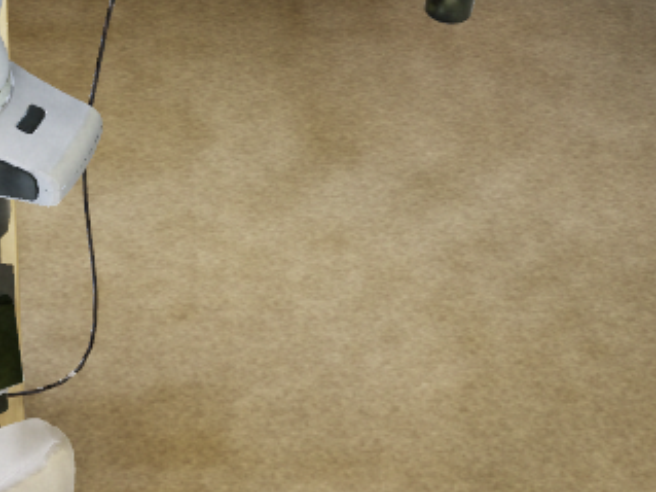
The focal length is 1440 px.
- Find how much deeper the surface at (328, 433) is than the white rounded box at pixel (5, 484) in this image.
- 1.24 metres
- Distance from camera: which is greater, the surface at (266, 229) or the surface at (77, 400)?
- The surface at (266, 229)
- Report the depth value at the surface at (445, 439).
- 2.20 metres
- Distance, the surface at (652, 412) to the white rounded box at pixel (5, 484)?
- 1.53 metres
